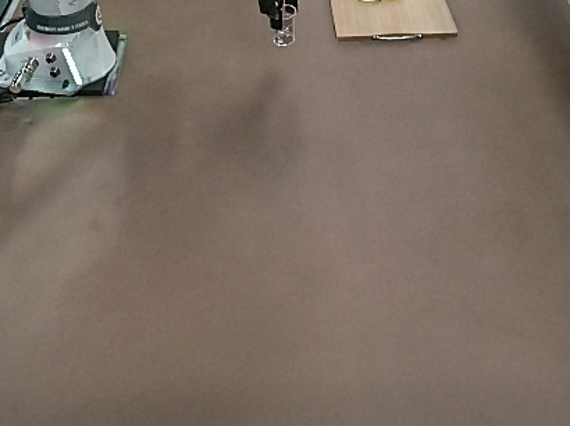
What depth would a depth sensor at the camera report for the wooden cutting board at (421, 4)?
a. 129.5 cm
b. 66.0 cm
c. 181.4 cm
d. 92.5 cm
a

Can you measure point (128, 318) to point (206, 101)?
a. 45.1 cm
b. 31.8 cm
a

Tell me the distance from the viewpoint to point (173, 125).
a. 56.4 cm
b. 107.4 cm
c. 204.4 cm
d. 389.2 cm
b

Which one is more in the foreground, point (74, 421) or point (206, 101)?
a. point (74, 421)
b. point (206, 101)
a

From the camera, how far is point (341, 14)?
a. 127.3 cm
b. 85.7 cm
a

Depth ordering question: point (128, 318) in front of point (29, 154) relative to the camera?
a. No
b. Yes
b

